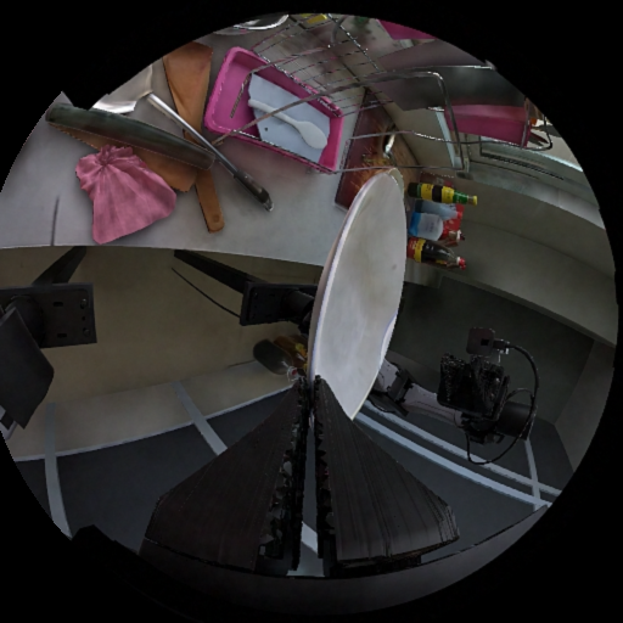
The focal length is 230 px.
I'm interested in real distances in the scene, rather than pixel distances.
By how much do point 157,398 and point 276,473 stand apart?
1254mm

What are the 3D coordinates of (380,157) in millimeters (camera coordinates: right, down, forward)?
(196, -440, 533)

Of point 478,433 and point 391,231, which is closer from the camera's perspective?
point 391,231

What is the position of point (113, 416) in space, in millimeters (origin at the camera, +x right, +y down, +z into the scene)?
(-902, 480, 692)

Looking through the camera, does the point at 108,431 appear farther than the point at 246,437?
Yes

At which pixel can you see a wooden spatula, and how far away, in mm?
(178,180), 225 mm

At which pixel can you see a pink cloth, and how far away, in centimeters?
[141,201], 19.9 centimeters

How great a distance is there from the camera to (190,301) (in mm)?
1053

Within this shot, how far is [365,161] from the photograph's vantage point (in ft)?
1.612

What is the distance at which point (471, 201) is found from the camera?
60.1 cm

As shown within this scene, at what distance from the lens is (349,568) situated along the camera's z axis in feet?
0.081

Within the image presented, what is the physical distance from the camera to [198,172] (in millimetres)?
245

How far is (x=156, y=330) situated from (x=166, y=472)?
2.173 ft

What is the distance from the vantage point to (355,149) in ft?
1.469

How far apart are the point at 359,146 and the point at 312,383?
578 millimetres

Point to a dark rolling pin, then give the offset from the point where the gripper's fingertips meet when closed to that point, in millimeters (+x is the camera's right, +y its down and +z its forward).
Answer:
[198, 156], offset (-136, -221, 113)

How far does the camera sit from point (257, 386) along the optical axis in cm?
130.6

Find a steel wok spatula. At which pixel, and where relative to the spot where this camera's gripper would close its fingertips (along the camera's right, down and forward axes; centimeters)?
(261,196), offset (-7.9, -21.2, 22.4)

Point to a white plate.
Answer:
(359,250)

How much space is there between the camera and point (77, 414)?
57.5 centimetres

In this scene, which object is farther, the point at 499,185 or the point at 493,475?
the point at 493,475

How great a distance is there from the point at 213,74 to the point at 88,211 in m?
0.255
